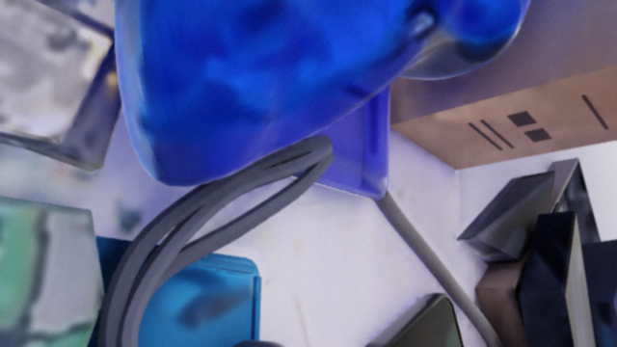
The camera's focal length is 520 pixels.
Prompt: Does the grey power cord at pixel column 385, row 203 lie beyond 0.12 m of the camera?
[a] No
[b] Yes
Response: [b] Yes

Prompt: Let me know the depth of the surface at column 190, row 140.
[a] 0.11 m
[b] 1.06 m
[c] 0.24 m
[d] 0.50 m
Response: [a] 0.11 m

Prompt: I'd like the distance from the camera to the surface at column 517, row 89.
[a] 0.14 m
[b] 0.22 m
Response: [b] 0.22 m

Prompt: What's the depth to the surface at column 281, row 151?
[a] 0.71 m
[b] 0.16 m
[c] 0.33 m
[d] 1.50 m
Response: [b] 0.16 m

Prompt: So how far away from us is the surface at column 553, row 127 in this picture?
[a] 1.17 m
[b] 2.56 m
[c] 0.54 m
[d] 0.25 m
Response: [d] 0.25 m

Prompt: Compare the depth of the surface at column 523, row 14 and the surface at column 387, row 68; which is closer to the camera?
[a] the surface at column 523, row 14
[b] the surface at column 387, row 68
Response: [b] the surface at column 387, row 68

